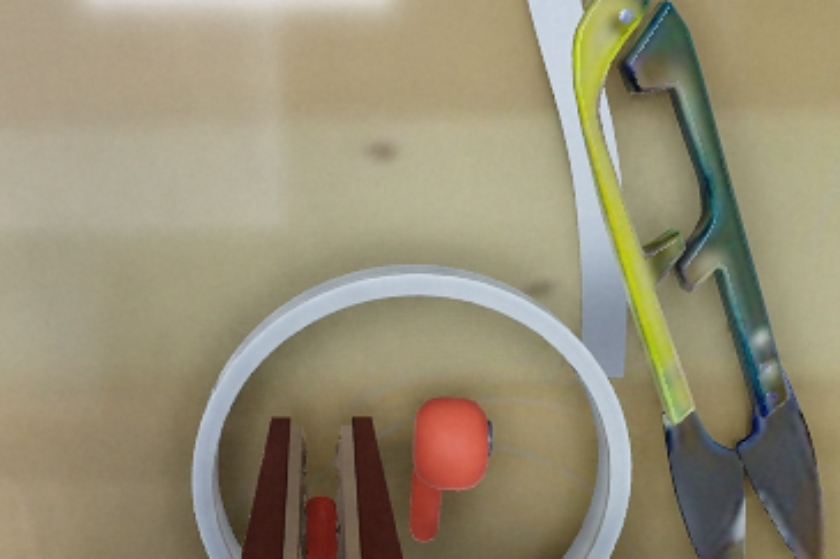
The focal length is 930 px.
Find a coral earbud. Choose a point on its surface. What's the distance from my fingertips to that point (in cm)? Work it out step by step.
Where the fingertips would meet: at (321, 476), depth ≈ 16.7 cm
Coral earbud: at (449, 429), depth ≈ 17.2 cm
Ahead = object depth − fingertip depth = 17.2 − 16.7 = 0.5 cm
Right of the fingertips ≈ 2.4 cm
Down from the fingertips ≈ -0.8 cm
Total distance = √(ahead² + right² + down²) = √(0.5² + 2.4² + (-0.8)²) = 2.6 cm
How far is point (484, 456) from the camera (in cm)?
17.3
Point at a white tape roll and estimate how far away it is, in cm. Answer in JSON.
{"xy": [594, 539], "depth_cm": 18.7}
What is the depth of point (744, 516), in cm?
19.2
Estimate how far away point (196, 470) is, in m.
0.182
